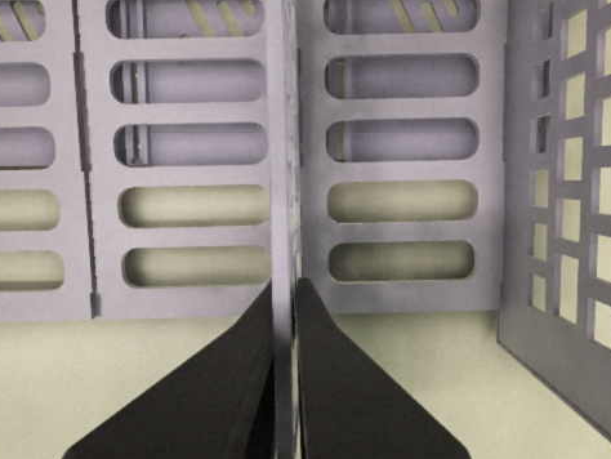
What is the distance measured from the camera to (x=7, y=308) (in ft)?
0.593

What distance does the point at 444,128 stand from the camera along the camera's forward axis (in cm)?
18.4

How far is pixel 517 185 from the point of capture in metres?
0.164

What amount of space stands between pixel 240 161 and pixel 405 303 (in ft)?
0.278

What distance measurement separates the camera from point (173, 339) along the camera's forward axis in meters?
0.196

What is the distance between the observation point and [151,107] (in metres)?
0.173

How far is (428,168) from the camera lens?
17.5cm

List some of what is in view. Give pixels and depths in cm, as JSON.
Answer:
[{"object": "grey slotted panel", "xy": [83, 230], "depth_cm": 17.8}]

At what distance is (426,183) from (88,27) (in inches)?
5.49

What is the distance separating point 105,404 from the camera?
199 millimetres

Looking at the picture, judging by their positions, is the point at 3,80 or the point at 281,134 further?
the point at 3,80

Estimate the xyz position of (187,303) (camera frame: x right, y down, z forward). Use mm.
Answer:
(-45, 28, 180)

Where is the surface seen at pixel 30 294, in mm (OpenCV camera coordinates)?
(-105, 25, 180)

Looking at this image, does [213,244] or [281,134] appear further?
[213,244]

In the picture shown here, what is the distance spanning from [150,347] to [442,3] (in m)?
0.180

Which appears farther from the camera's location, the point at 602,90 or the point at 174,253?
the point at 174,253

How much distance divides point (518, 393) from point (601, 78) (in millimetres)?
136

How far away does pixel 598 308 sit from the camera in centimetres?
19.4
